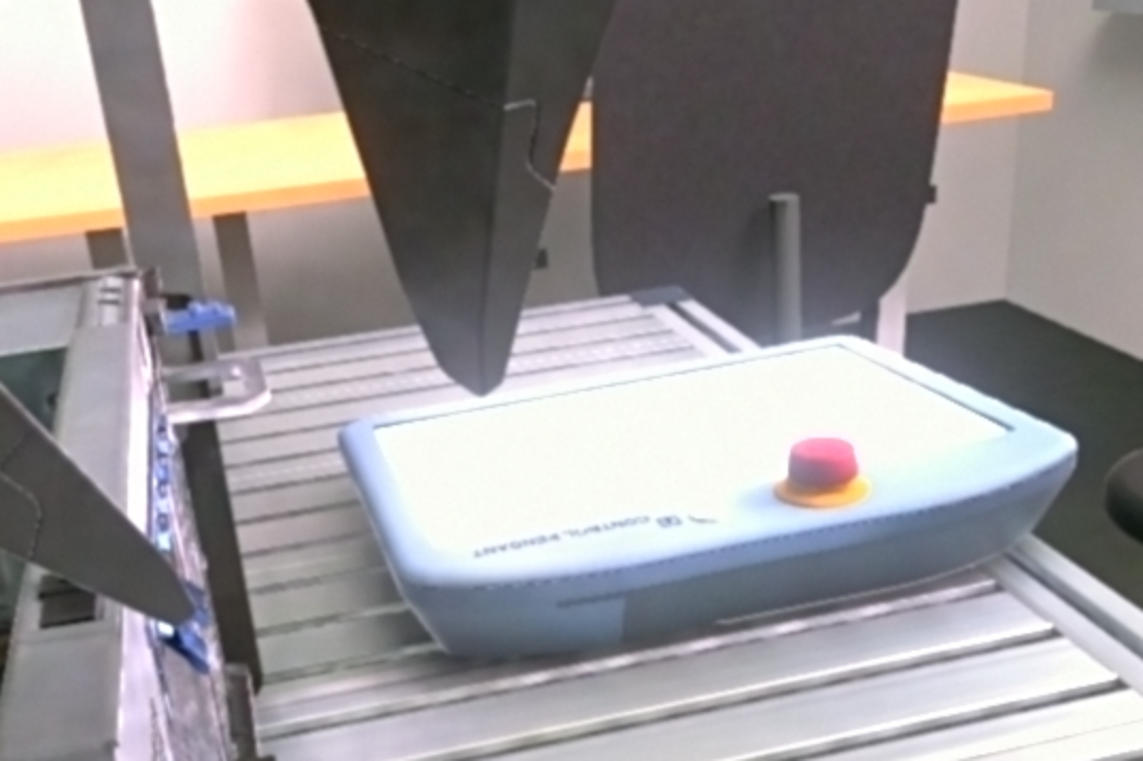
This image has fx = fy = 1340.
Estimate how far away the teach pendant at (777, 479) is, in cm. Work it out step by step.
Actual size ≈ 29.3 cm
Edge pixels: (382, 550), (1059, 430)
Size in pixels = √((1059 - 382)² + (550 - 430)²) = 688 px
Distance from the camera = focal length · actual size / size in pixels = 1340 · 29.3 / 688 = 57.1 cm
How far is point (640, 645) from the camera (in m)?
0.54
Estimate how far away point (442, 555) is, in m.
0.52
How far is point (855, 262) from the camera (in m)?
1.74
